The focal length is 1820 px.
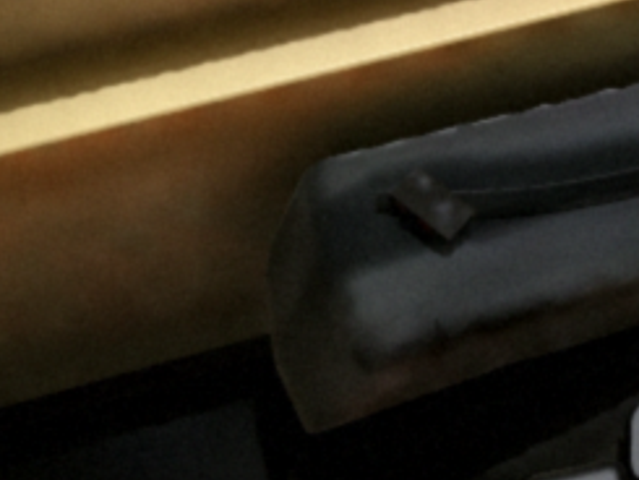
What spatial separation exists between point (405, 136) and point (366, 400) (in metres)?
0.038

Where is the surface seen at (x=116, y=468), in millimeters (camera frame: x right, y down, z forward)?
(-31, 35, 282)

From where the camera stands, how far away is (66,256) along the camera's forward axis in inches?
10.26

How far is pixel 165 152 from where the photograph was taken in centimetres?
24.2

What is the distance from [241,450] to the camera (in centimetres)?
28.3

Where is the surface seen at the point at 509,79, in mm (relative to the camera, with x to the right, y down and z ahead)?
(26, -22, 251)

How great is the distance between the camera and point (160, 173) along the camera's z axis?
24.7 cm

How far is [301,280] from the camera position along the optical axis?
249mm

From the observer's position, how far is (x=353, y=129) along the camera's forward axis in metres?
0.251

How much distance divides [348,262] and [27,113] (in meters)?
0.044

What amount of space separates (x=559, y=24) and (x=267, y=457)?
0.278ft

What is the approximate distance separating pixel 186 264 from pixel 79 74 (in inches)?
1.84

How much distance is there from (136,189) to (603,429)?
3.00 inches

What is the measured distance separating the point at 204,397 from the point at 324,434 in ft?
0.065

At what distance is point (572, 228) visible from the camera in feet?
0.789

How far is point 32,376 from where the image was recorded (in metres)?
0.294

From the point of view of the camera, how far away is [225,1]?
23.6cm

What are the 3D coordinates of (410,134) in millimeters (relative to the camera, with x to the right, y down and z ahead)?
(13, -15, 257)
